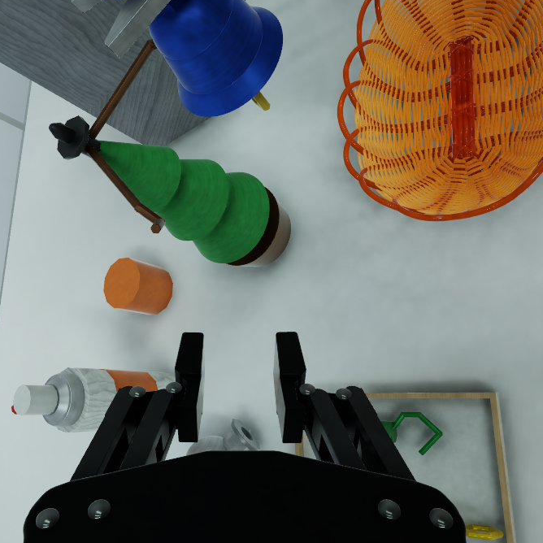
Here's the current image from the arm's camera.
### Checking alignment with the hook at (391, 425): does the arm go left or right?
Right

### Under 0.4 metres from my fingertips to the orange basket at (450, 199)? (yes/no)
Yes

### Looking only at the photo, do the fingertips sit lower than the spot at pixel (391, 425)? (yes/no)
No

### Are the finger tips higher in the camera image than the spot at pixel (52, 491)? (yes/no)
Yes

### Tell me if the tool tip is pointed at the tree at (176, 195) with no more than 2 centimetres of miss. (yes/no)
No

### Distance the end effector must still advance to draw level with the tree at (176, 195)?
About 13.6 centimetres

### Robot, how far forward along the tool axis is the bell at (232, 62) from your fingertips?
About 3.6 centimetres

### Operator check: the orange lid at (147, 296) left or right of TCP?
Left

